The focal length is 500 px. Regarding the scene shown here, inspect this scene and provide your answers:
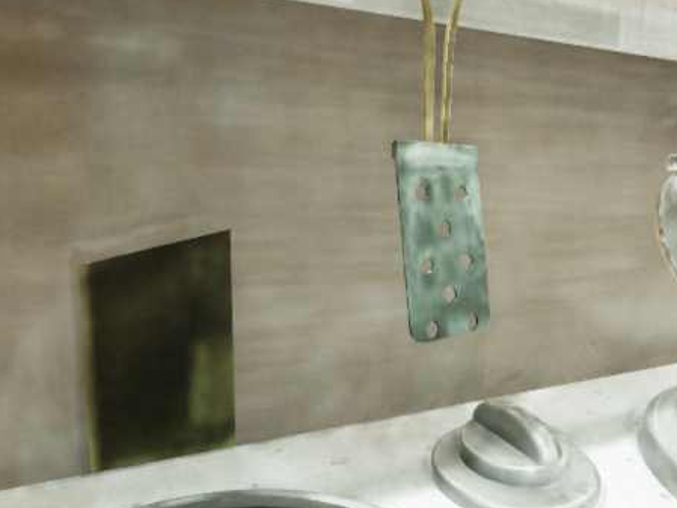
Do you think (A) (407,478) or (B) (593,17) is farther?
(B) (593,17)

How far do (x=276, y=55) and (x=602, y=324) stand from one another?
189 mm

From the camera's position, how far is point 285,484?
15.4cm

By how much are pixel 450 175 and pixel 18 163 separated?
0.398 feet

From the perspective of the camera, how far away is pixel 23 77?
14.7 cm

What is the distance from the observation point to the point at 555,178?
0.210 meters

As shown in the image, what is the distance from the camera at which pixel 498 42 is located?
19.3cm

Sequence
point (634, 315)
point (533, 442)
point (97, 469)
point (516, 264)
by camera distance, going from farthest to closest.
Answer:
1. point (634, 315)
2. point (516, 264)
3. point (97, 469)
4. point (533, 442)

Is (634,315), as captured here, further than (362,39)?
Yes

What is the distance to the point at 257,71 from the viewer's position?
166 millimetres

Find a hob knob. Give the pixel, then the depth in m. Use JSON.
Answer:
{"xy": [534, 460], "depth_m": 0.140}

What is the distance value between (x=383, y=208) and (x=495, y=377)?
0.301ft

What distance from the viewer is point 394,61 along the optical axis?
0.591 feet

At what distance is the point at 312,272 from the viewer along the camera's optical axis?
0.180 metres

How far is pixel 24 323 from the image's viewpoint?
155 mm

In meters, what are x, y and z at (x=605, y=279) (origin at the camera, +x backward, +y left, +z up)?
(-0.226, -0.127, -0.012)

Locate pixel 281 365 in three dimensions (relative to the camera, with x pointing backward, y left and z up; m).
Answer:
(-0.181, 0.020, -0.040)

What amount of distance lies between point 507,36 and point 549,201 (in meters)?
0.071

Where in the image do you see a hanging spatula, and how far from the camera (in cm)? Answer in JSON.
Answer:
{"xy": [444, 177], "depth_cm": 12.5}
